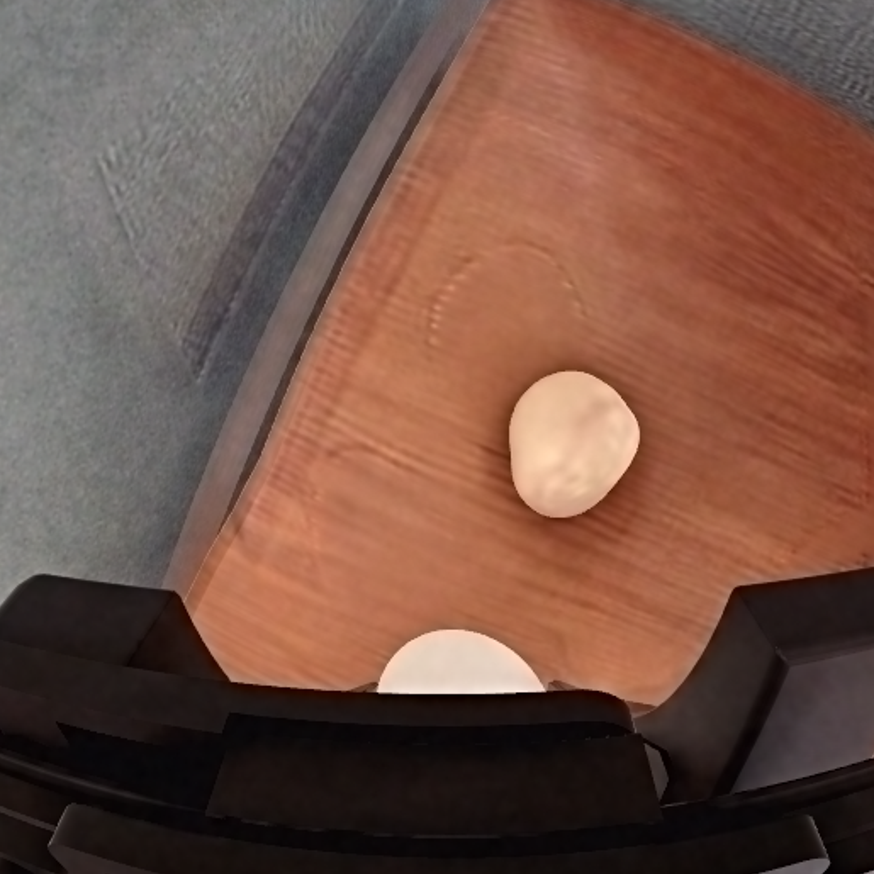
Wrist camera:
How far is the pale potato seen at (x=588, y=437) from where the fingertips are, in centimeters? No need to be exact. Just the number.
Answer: 9
